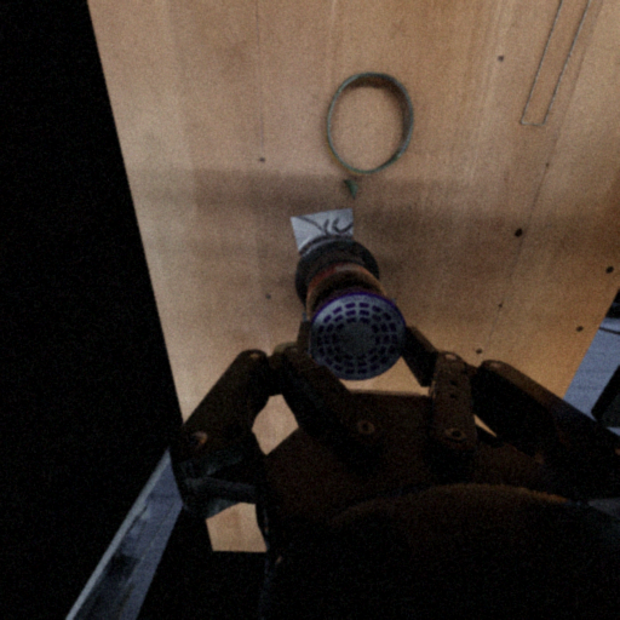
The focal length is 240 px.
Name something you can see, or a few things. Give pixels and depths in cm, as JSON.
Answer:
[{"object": "dark grey holder", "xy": [314, 246], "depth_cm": 28.1}, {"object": "short round cylinder", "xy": [391, 82], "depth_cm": 21.5}]

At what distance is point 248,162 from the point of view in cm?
25.5

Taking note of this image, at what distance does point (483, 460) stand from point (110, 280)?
66.3 centimetres

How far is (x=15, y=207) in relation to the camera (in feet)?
1.296

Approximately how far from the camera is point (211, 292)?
308 mm

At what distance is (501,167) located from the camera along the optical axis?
0.836 ft

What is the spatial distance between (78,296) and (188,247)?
1.074 feet

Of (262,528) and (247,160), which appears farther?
(247,160)

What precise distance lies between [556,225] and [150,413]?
0.980 meters

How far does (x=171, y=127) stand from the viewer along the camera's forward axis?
9.62 inches

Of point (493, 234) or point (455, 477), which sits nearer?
point (455, 477)

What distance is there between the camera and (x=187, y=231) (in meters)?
0.281

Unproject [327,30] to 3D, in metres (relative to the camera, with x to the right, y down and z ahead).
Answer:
(0.016, -0.253, 0.217)

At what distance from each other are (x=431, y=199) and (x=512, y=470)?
0.895 ft

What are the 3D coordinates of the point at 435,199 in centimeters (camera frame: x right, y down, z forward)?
(14.0, -12.4, 26.7)

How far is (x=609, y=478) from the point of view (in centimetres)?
6.6

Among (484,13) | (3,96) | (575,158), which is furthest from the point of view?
(3,96)

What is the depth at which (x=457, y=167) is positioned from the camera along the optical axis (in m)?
0.255
